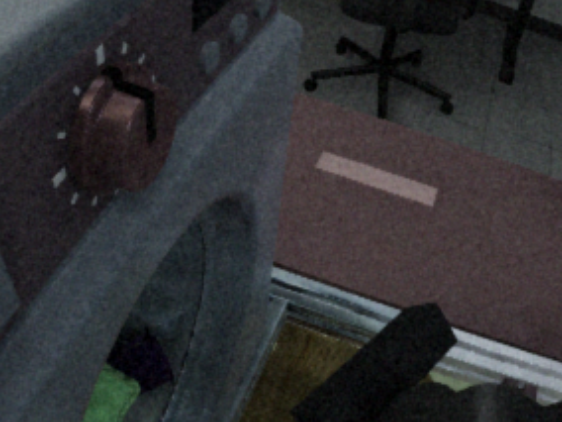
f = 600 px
depth reading for the laundry machine dial located at (133, 109): 18.6 centimeters
depth reading for the purple towel located at (151, 357): 43.8 centimeters
depth reading for the point at (384, 258): 90.5 centimeters
depth reading for the point at (359, 230): 94.1 centimeters
depth reading for the point at (351, 286): 86.3 centimeters
depth reading for the point at (414, 248): 92.5 centimeters
